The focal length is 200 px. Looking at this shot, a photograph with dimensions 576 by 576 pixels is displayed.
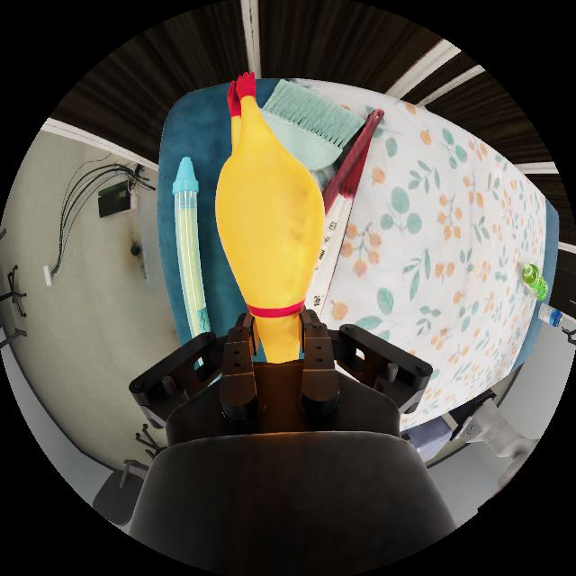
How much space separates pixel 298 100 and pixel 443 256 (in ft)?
1.002

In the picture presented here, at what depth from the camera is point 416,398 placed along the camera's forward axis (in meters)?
0.067

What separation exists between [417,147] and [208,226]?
31.5 centimetres

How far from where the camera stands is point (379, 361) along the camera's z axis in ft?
0.275

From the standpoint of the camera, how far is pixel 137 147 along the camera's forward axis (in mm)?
406

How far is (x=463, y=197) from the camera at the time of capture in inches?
8.91

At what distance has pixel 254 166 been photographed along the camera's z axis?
0.093 m

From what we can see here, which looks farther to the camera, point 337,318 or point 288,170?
point 337,318

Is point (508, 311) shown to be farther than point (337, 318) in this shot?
Yes

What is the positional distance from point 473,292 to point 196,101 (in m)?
0.561

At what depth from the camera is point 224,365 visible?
74 mm

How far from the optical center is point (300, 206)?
100mm

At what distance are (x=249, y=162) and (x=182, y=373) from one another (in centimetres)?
11.2

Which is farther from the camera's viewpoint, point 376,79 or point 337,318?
point 376,79

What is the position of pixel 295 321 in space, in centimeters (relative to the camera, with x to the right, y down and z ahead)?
(0.5, 2.3, 13.5)

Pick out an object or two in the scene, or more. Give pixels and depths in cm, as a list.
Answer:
- dark rectangular box (125, 202): 77.3 cm
- yellow rubber chicken (250, 191): 9.4 cm
- blue green toy water gun (188, 228): 19.8 cm

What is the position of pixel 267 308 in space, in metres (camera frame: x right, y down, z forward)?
(-0.012, 0.012, 0.123)

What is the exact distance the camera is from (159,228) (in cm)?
21.9
